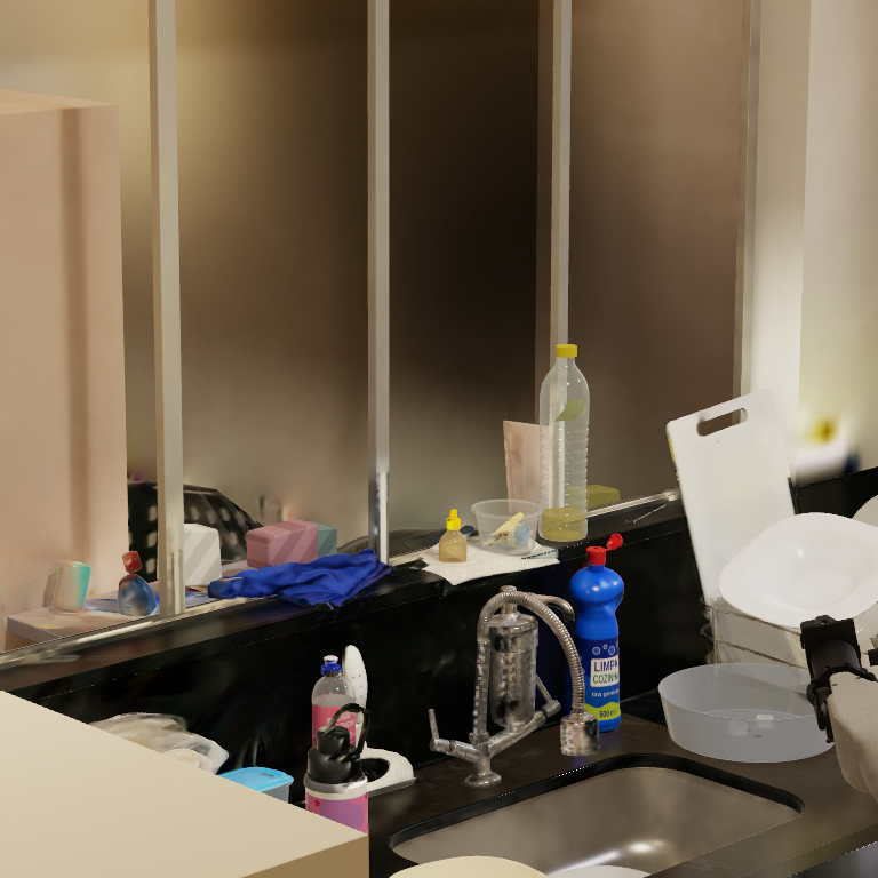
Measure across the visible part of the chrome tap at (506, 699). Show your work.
True span ≈ 24.1 cm
Opposite edges: (482, 787), (530, 615)
Apparent span = √((530 - 482)² + (787 - 615)²) = 179 px
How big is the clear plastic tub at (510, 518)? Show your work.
True span ≈ 8.3 cm
Opposite edges: (477, 527), (537, 527)
Apparent span = 537 - 477 = 60 px
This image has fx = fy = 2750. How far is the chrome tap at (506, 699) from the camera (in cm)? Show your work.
Depth = focal length · true span / apparent span = 2750 · 24.1 / 179 = 370.3 cm
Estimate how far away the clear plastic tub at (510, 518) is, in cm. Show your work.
Depth = focal length · true span / apparent span = 2750 · 8.3 / 60 = 380.4 cm
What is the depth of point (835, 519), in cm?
366.9
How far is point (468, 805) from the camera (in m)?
3.624
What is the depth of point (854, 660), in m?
3.372
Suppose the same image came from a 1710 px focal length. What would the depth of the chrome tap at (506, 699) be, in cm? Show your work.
Depth = focal length · true span / apparent span = 1710 · 24.1 / 179 = 230.2 cm
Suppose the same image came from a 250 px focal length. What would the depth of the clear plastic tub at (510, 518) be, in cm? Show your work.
Depth = focal length · true span / apparent span = 250 · 8.3 / 60 = 34.6 cm
